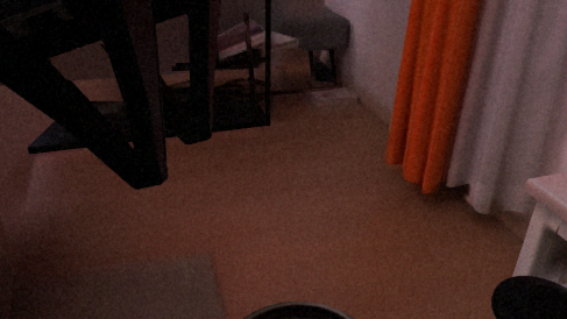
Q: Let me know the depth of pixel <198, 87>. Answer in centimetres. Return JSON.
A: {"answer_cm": 21.8}
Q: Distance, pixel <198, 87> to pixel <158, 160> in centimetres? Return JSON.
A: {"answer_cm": 5.1}
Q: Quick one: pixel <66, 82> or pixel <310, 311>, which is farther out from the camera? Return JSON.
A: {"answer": "pixel <310, 311>"}
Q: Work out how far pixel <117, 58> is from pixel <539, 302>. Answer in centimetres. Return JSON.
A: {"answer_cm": 17.5}
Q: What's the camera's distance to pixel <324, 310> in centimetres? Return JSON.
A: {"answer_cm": 26.4}
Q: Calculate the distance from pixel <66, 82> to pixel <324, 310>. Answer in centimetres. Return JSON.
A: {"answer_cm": 17.4}
